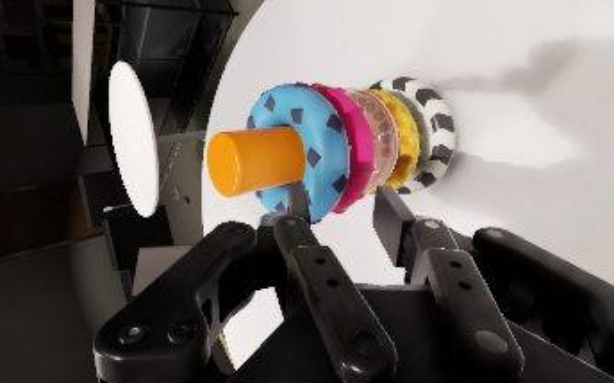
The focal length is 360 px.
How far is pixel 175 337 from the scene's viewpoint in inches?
2.90

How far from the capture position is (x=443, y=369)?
0.256 feet

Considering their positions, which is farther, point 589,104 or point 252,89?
point 252,89

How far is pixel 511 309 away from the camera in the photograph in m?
0.13

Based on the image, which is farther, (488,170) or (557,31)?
(488,170)

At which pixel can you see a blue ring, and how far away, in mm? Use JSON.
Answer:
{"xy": [320, 129], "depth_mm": 207}

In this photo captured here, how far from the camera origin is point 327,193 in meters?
0.22

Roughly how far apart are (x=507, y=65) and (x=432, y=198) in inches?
4.86

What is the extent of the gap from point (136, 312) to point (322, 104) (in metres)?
0.16

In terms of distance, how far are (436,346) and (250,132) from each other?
0.16 meters

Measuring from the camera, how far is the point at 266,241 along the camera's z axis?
0.12m

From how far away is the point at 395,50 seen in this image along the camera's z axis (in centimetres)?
32.4

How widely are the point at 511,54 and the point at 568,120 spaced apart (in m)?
0.06

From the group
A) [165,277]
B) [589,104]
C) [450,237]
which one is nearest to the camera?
[165,277]

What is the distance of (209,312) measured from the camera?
0.335 feet

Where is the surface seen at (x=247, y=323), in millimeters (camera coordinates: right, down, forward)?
(-120, 245, 691)

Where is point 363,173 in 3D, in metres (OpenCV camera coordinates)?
(0.033, -0.013, 0.230)

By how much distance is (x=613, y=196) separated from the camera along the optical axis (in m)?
0.24
